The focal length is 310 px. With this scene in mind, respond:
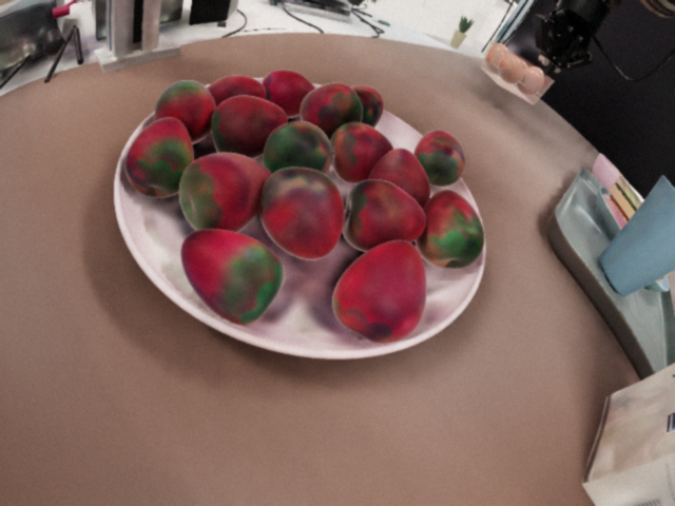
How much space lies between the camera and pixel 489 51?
35.9 centimetres

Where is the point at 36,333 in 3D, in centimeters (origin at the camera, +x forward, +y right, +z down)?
(7.2, -11.1, 3.0)

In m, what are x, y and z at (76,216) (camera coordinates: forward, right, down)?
(0.104, -0.118, -0.016)

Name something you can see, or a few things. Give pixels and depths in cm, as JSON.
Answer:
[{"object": "fruit", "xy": [167, 136], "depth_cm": 10.0}, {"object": "blue cup", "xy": [634, 266], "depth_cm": 18.6}, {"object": "clear plastic container", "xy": [521, 85], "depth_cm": 34.4}]

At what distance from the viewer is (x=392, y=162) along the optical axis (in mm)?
135

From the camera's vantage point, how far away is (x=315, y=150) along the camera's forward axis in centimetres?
11.9

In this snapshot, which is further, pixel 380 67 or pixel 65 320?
pixel 380 67

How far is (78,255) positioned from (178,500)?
99 millimetres

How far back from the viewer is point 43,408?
60 millimetres

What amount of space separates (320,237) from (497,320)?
108 millimetres

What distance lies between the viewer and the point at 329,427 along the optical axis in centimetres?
9.3

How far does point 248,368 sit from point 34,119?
224 millimetres

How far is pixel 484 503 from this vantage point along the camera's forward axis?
86mm

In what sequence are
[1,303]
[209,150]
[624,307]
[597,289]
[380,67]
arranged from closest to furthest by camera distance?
1. [1,303]
2. [209,150]
3. [597,289]
4. [624,307]
5. [380,67]

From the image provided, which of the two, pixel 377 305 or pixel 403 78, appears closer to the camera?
pixel 377 305

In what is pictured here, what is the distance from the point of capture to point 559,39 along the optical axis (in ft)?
0.97

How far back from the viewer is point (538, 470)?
99 millimetres

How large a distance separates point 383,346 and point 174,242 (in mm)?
85
